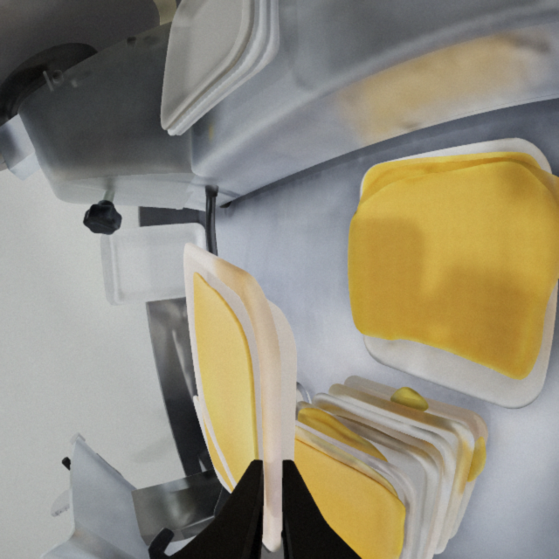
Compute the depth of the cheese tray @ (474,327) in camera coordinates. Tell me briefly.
About 13.4 cm from the camera.
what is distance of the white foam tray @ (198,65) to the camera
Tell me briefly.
About 15.7 cm from the camera.
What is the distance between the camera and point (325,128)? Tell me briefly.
Looks like 14.4 cm.
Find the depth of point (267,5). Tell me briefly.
9.3 cm from the camera.
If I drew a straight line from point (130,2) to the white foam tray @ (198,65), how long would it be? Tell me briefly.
~14.4 cm
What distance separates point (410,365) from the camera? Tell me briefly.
Depth: 17.1 cm.
